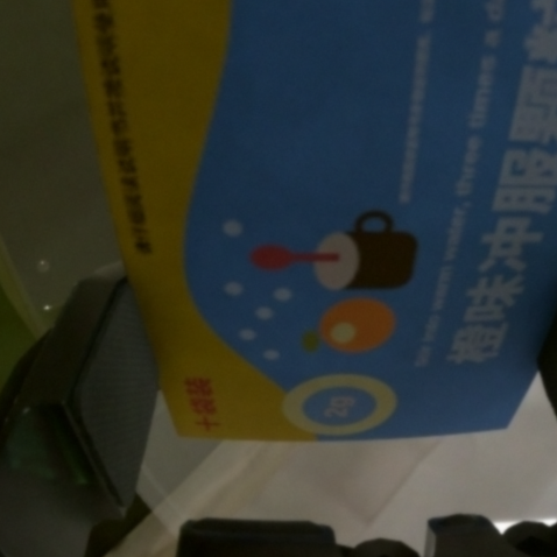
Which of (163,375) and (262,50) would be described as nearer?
(262,50)

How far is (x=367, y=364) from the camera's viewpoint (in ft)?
0.307

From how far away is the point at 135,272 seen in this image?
0.080 metres

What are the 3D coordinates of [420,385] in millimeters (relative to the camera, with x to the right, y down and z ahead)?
(27, 21, 98)

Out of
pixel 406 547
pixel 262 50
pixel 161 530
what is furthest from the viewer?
pixel 161 530

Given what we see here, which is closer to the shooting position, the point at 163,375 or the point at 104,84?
the point at 104,84

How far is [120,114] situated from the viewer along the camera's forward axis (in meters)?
0.062

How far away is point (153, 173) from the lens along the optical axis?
67 mm

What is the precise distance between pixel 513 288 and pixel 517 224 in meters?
0.014

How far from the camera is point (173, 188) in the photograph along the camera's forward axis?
6.9cm

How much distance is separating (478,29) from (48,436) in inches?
2.85

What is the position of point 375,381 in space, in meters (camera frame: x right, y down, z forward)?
(0.018, 0.020, 0.098)

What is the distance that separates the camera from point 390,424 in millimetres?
109

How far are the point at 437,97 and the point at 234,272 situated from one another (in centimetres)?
3.9

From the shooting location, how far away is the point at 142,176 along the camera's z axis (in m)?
0.068

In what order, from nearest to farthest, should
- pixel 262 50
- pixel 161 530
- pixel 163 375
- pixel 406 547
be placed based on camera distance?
1. pixel 406 547
2. pixel 262 50
3. pixel 163 375
4. pixel 161 530

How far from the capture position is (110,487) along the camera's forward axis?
70 millimetres

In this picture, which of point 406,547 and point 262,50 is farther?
point 262,50

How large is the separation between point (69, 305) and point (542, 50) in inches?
2.89

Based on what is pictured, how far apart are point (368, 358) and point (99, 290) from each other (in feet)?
0.156

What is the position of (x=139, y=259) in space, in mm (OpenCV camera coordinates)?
(-21, -3, 78)

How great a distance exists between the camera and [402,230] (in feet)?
0.238
